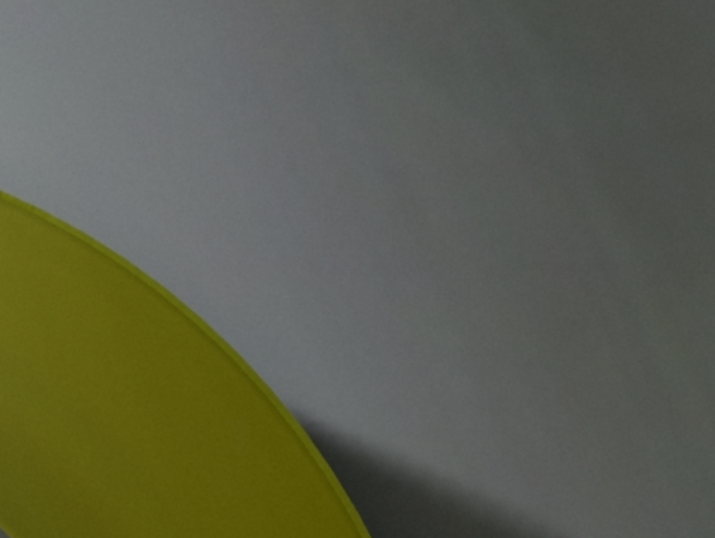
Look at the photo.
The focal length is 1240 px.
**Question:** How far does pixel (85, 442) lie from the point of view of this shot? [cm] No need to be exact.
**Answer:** 10 cm, roughly.

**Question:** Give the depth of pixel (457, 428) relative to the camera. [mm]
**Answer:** The camera is 167 mm from pixel (457, 428).

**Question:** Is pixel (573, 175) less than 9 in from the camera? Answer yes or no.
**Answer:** Yes

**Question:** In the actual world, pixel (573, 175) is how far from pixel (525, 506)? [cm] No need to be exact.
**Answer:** They're about 5 cm apart.

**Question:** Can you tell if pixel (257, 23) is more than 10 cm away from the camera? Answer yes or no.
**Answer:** Yes

